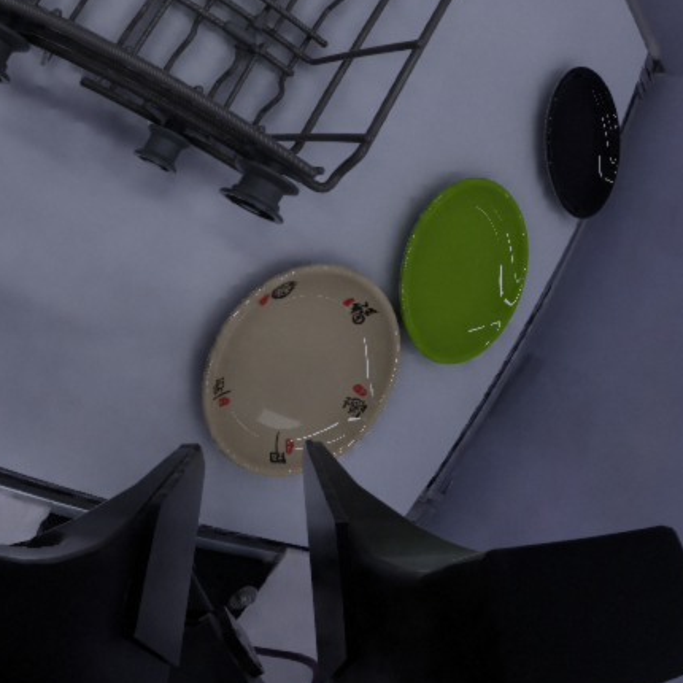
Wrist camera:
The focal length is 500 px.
viewer distance to the spot at (173,505) (metres): 0.100
the beige plate located at (327,342) range from camera (metres): 0.349
straight-line distance the spot at (232,353) to the spot at (308,374) (metres): 0.063
the green plate located at (447,259) depth (metres): 0.390
depth of the spot at (10,7) (metres): 0.111
